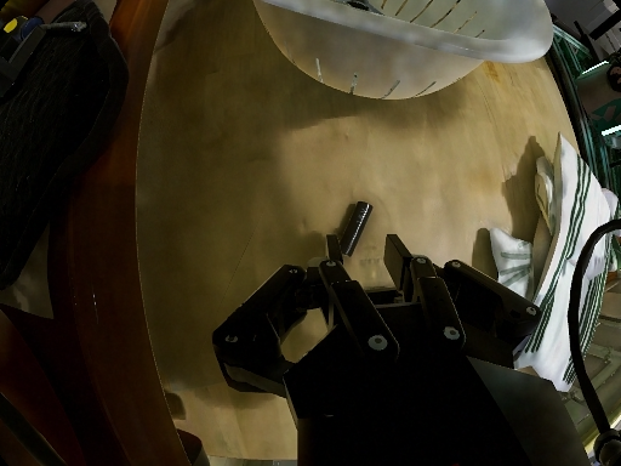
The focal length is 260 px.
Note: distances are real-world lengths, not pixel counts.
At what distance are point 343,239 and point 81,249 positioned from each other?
0.620ft

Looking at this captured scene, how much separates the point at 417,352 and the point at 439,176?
21.4cm

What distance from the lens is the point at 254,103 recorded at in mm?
243

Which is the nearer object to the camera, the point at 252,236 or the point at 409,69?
the point at 409,69

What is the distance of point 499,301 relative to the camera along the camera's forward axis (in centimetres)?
9.2

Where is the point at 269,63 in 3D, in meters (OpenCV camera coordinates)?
(-0.045, -0.186, 0.245)

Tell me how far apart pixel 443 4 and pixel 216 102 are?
27.8 cm

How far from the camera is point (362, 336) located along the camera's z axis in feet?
0.250

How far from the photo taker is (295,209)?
0.780 ft

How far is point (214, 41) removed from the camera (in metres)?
0.248

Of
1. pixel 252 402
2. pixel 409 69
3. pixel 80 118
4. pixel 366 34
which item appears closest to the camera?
pixel 80 118

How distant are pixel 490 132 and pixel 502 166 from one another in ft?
0.139

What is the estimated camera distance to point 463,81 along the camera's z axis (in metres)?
0.246

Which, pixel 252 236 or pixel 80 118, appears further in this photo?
pixel 252 236

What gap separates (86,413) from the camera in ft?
0.239

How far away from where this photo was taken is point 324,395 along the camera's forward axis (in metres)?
0.063

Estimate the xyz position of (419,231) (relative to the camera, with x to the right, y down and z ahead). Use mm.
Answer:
(104, -2, 237)
